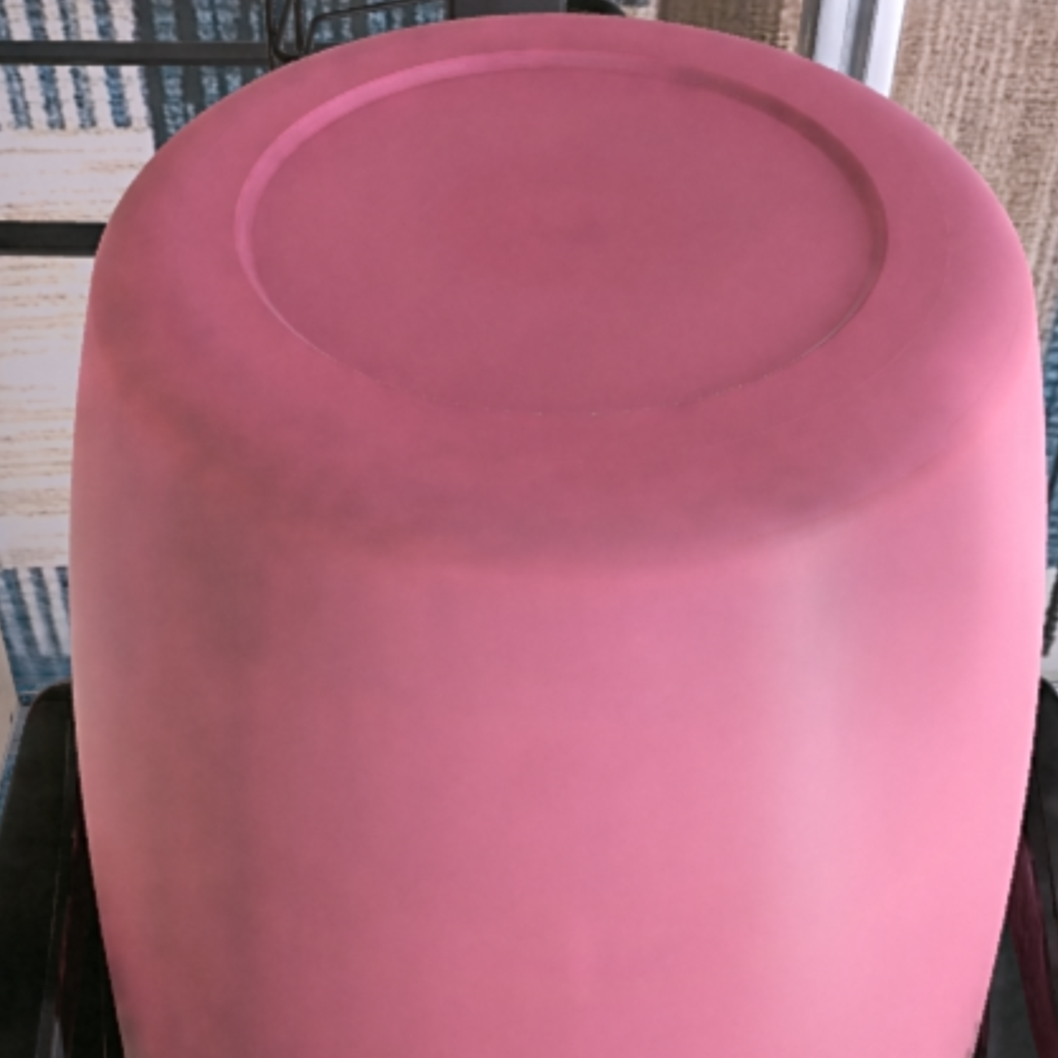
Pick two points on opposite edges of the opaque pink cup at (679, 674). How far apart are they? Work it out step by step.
Real size ≈ 6.0 cm
Opposite edges: (73, 674), (1039, 674)
Size in pixels = 1039 - 73 = 966 px
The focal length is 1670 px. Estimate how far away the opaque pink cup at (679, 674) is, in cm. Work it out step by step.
Distance = focal length × real size / size in pixels = 1670 × 6.0 / 966 = 10.4 cm
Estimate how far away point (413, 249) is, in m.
0.102
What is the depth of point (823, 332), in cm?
9.5
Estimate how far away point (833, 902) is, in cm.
9.7
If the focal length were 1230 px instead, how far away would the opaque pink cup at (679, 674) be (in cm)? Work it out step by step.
Distance = focal length × real size / size in pixels = 1230 × 6.0 / 966 = 7.6 cm
